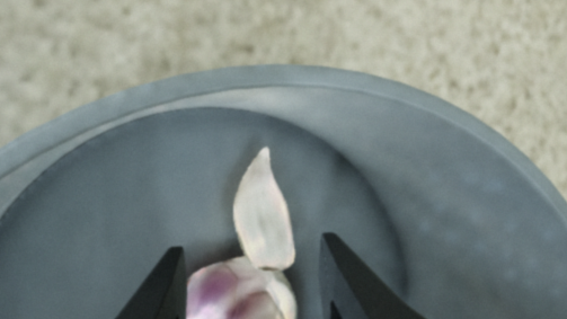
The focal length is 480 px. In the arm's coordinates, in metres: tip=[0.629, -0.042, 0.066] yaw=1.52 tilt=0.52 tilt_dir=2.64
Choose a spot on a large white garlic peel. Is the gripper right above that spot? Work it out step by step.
Large white garlic peel: at (253, 198)
Spot straight below the gripper: (210, 211)
Gap right in the picture ~ 0.014 m
Gap up in the picture ~ 0.004 m
Picture right, in the arm's axes = (cos(yaw), sin(yaw)) = (cos(1.52), sin(1.52)) = (0.051, 0.999)
Picture up, in the arm's axes = (-sin(yaw), cos(yaw)) = (-0.999, 0.051)
Move = gap right * picture right + gap up * picture up = 0.014 * (0.051, 0.999) + 0.004 * (-0.999, 0.051) = (-0.003, 0.014) m
Goal = tip + move = (0.629, -0.042) + (-0.003, 0.014) = (0.626, -0.028) m
Distance to move = sqrt((-0.003)**2 + 0.014**2) = 0.014 m
Lined up (within 0.02 m)? 0.014 < 0.02, so yes
